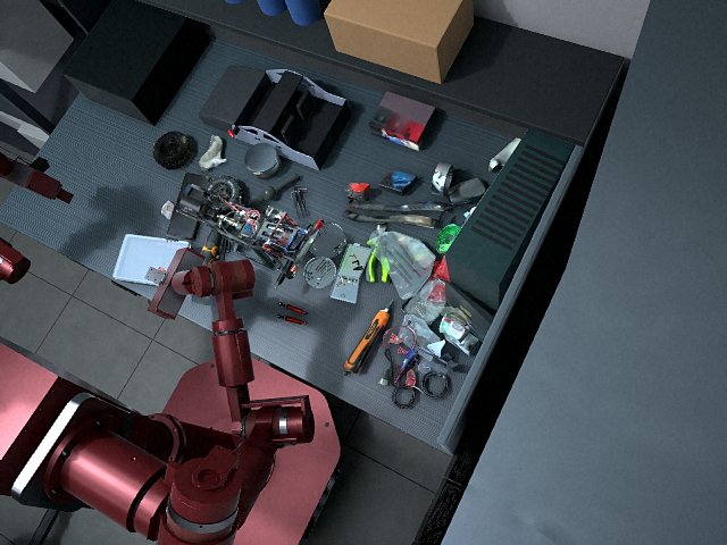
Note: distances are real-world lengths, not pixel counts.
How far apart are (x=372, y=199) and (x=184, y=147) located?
497mm

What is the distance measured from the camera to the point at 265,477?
3.340 ft

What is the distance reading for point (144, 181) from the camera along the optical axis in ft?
5.302

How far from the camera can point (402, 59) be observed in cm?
112.0

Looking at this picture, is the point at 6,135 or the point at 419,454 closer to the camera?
the point at 419,454

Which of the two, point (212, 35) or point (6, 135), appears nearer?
point (212, 35)

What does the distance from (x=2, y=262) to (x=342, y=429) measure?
3.683ft

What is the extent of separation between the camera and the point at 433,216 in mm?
1433

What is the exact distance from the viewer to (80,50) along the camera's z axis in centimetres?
164.3

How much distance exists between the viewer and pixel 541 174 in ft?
3.620

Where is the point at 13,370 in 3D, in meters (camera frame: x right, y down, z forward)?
(-0.469, 0.132, 0.851)

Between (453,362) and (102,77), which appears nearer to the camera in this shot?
(453,362)

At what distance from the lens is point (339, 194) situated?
4.912ft

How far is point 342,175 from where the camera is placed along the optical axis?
1513mm

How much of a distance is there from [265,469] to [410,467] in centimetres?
104.1

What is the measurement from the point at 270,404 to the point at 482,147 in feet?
2.496

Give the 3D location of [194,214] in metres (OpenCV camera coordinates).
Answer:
(-0.365, -0.126, 1.375)
